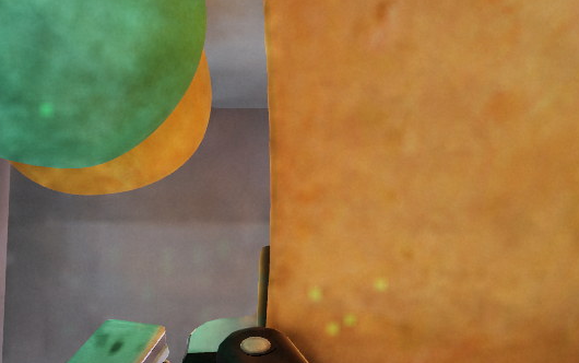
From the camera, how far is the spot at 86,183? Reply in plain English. From the viewpoint of this photo, the spot at 86,183 is 23.0 centimetres away.
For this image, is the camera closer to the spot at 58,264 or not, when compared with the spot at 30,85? no
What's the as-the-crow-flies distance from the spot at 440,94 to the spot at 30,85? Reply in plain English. The Euclidean distance from the spot at 440,94 to the spot at 30,85 measures 8.0 centimetres.
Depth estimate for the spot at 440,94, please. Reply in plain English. The spot at 440,94 appears at a camera distance of 12.5 centimetres.
